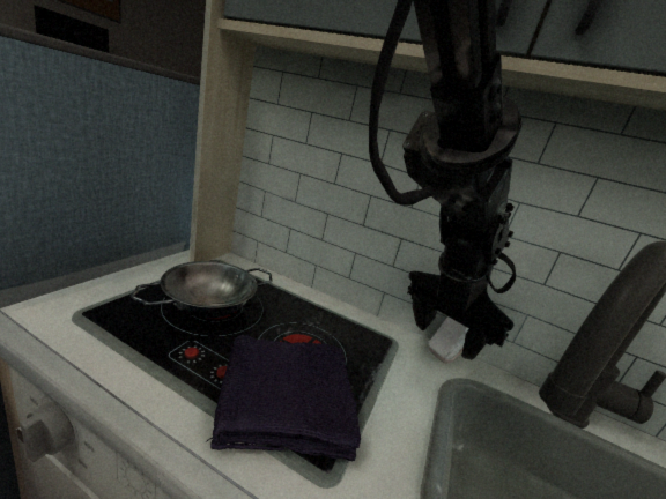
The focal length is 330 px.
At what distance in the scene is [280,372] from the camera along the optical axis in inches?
10.44

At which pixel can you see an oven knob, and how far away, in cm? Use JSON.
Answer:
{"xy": [41, 438], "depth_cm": 25.1}

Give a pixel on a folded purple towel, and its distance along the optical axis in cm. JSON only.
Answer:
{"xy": [305, 396], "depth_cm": 24.7}

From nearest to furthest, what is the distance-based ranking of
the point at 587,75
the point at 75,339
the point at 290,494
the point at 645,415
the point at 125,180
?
the point at 290,494, the point at 587,75, the point at 75,339, the point at 645,415, the point at 125,180

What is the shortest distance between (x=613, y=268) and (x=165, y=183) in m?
0.57

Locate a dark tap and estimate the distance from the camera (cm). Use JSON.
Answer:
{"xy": [657, 379], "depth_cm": 29.8}

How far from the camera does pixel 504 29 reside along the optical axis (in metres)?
0.25

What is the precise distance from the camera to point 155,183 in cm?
48.1

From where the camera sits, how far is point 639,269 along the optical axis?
21.2 cm

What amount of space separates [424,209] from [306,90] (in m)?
0.20

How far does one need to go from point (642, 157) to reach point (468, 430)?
301 mm

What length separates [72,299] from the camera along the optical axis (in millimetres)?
319

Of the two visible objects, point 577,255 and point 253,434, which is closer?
point 253,434

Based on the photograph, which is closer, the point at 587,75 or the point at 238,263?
the point at 587,75

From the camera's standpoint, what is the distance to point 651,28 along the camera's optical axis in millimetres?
222

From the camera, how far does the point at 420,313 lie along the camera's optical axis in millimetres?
342

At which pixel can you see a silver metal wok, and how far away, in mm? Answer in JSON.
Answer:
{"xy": [206, 281], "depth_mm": 383}

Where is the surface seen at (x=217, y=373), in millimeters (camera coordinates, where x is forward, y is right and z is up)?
(268, -97, -103)

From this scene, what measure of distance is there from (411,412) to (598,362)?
0.478 ft

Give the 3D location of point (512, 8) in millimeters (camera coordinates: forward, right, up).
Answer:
(247, 133, 179)

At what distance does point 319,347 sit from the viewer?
305 mm
